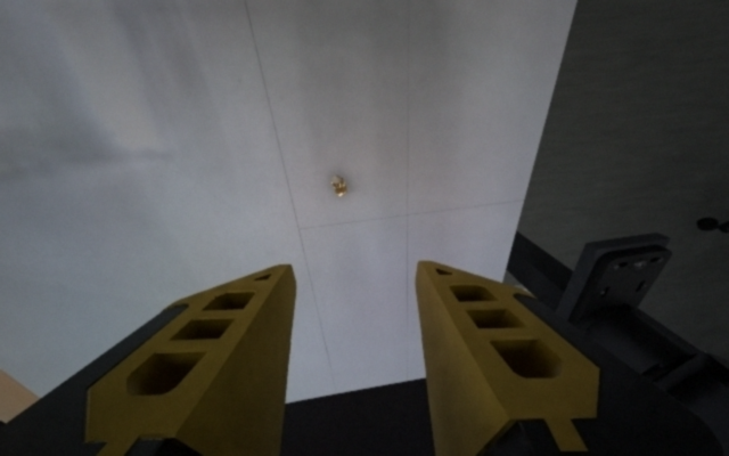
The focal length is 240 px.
Question: Is the point at (220, 250) inside 40 centimeters of the manipulator's finger tips? Reply YES or NO.
Answer: YES

Question: Must the jaws be moved left so they line up with the point at (67, 124)? Reply YES or NO.
Answer: YES

Question: How far is it, along the gripper's heading, from the fingertips to the point at (67, 124)?
Answer: 9.1 centimeters

Question: Looking down the gripper's axis, how far ahead of the tips is the point at (620, 353)?
Answer: 4.3 centimeters

